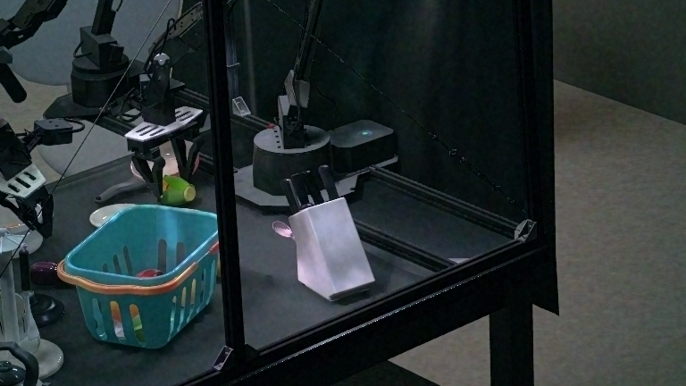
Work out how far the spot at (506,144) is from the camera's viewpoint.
4.12 m or so.
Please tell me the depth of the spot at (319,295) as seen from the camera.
It's 3.99 m away.
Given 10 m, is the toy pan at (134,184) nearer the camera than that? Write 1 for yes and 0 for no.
1
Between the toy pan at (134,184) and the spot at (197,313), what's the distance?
0.48 m
